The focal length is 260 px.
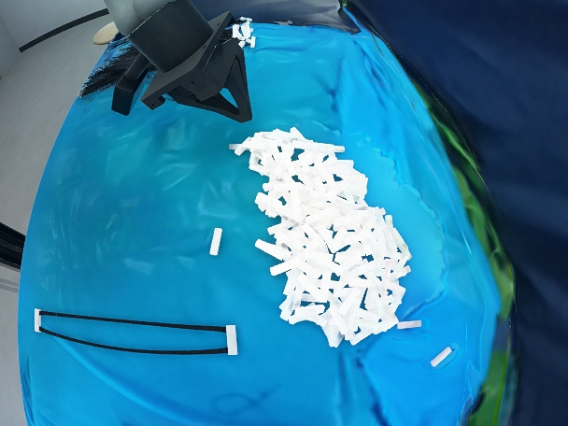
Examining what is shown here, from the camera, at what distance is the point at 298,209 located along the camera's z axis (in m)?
0.258

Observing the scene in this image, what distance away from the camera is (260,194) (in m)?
0.267

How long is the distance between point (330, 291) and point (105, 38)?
5.076ft

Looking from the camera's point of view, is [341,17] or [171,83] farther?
[341,17]

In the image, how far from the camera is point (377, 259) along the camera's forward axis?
24.5cm

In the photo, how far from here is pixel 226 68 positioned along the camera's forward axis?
17.2 cm

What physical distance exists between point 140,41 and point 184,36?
34mm

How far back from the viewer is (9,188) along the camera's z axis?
101.3 cm

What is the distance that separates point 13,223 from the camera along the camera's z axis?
93.3 cm

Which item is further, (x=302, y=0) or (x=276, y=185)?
(x=302, y=0)

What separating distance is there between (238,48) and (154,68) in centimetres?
28.1

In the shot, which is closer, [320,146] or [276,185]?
[276,185]

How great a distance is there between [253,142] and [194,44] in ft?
0.469

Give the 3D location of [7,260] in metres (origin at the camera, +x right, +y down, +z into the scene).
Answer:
(-0.715, 0.125, 0.375)

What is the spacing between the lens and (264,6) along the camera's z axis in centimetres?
46.1

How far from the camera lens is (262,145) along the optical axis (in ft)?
0.921

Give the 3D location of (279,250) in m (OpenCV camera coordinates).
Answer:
(-0.004, 0.036, 0.244)
